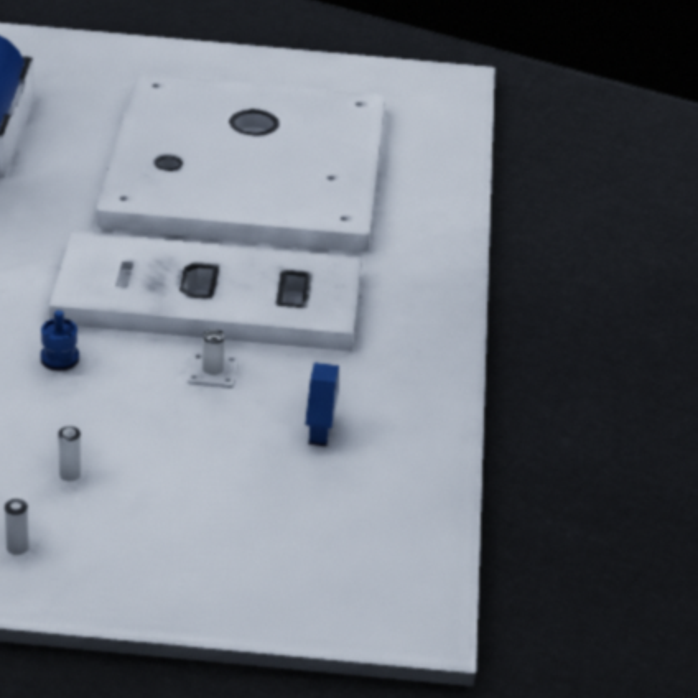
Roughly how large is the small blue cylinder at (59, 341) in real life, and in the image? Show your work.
Actual span ~ 2.4 cm
Endpoints: (59, 309), (59, 372)
Span in the image = 372 - 309 = 63 px
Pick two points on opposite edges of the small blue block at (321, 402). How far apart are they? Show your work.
Actual span ~ 3.0 cm
Endpoints: (317, 445), (326, 364)
Span in the image = sqrt((326 - 317)**2 + (445 - 364)**2) = 81 px
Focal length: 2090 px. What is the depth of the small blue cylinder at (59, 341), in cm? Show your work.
Depth = focal length * actual span / span in the image = 2090 * 2.4 / 63 = 79.6 cm
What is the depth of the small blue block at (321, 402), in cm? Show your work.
Depth = focal length * actual span / span in the image = 2090 * 3.0 / 81 = 77.4 cm
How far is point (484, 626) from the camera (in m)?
0.69
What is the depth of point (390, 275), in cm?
83.4
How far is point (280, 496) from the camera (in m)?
0.73
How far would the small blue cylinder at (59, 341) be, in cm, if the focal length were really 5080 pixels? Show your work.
Depth = focal length * actual span / span in the image = 5080 * 2.4 / 63 = 193.5 cm
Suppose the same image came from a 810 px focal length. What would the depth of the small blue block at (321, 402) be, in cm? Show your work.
Depth = focal length * actual span / span in the image = 810 * 3.0 / 81 = 30.0 cm
